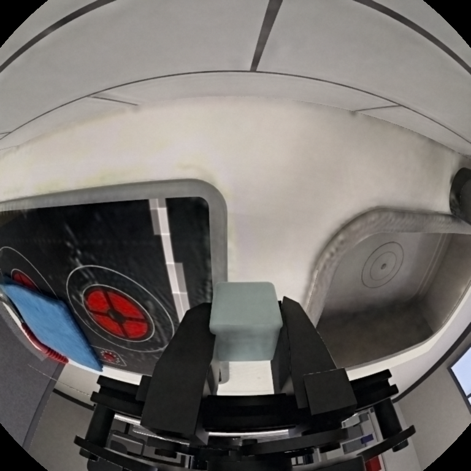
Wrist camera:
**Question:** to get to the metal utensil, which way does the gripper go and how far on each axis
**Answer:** left by 24.4 cm; down by 13.6 cm; forward by 1.7 cm

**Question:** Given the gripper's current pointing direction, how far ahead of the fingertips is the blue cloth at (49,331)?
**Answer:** approximately 1.9 cm

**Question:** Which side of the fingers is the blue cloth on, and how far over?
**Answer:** left by 19.7 cm

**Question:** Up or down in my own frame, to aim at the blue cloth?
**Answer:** down

